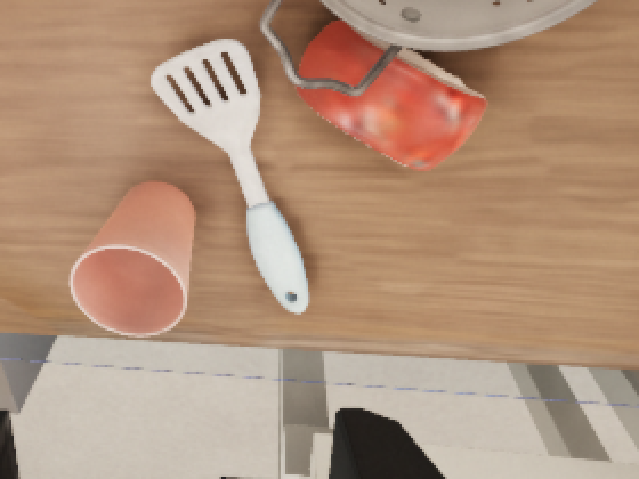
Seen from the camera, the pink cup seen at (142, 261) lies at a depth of 21 centimeters.
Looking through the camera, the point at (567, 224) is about 23 centimeters away.
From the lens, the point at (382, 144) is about 17 centimeters away.
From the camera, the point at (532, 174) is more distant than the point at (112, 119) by 3 centimeters.
